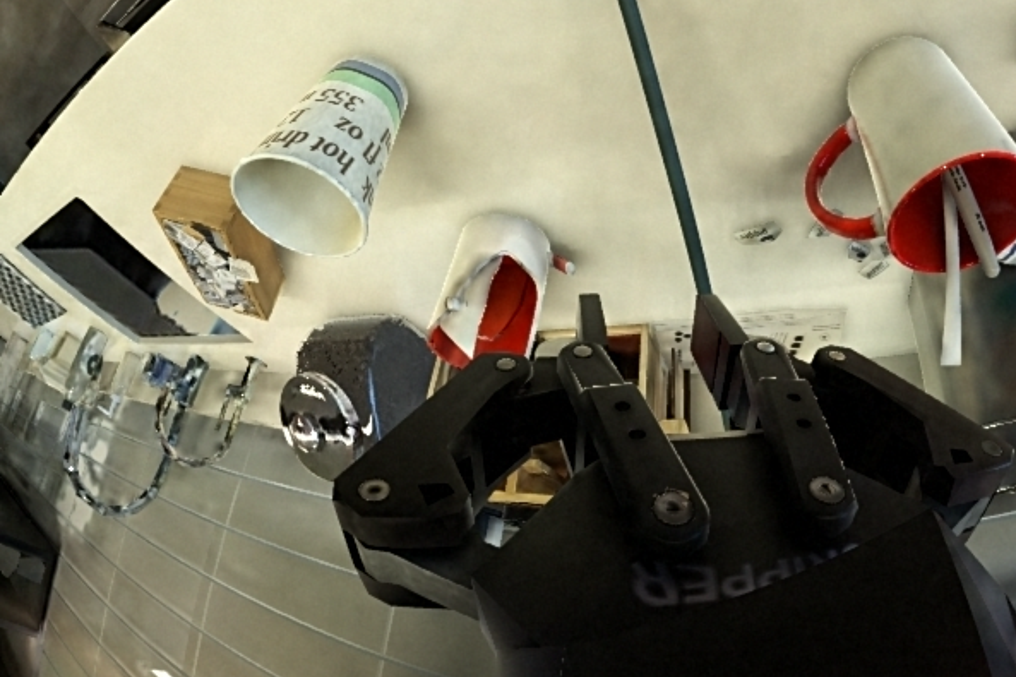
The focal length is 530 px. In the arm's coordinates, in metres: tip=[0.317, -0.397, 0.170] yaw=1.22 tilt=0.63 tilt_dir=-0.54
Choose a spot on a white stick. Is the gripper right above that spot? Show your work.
White stick: at (962, 194)
Going straight down, the gripper lands at: (650, 101)
Gap right in the image ≈ 0.175 m
Gap up in the image ≈ -0.004 m
Image right, in the arm's axes = (cos(yaw), sin(yaw)) = (cos(1.22), sin(1.22)) = (0.344, 0.939)
Image up, in the arm's axes = (-sin(yaw), cos(yaw)) = (-0.939, 0.344)
Move = gap right · image right + gap up · image up = 0.175 · (0.344, 0.939) + (-0.004) · (-0.939, 0.344) = (0.064, 0.163) m
New position = tip + move = (0.317, -0.397) + (0.064, 0.163) = (0.381, -0.234) m
Distance to move = √(0.064² + 0.163²) = 0.175 m
Lined up (within 0.02 m)? 0.175 ≥ 0.02, so no
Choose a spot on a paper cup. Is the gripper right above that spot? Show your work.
Paper cup: at (290, 194)
Going straight down, the gripper lands at: (650, 101)
Gap right in the image ≈ -0.217 m
Gap up in the image ≈ -0.075 m
Image right, in the arm's axes = (cos(yaw), sin(yaw)) = (cos(1.22), sin(1.22)) = (0.344, 0.939)
Image up, in the arm's axes = (-sin(yaw), cos(yaw)) = (-0.939, 0.344)
Move = gap right · image right + gap up · image up = -0.217 · (0.344, 0.939) + (-0.075) · (-0.939, 0.344) = (-0.004, -0.230) m
New position = tip + move = (0.317, -0.397) + (-0.004, -0.230) = (0.313, -0.627) m
Distance to move = √((-0.004)² + (-0.230)²) = 0.230 m
Lined up (within 0.02 m)? 0.230 ≥ 0.02, so no
